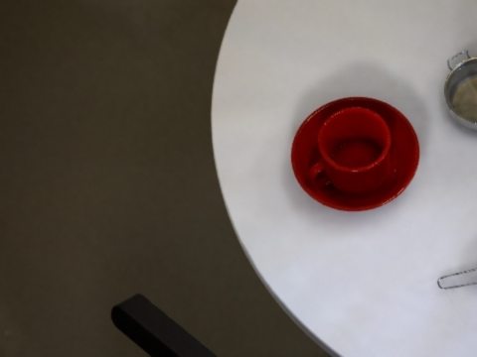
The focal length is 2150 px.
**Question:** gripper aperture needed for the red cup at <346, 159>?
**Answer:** 0.09 m

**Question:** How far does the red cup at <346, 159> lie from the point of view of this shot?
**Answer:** 2.78 m

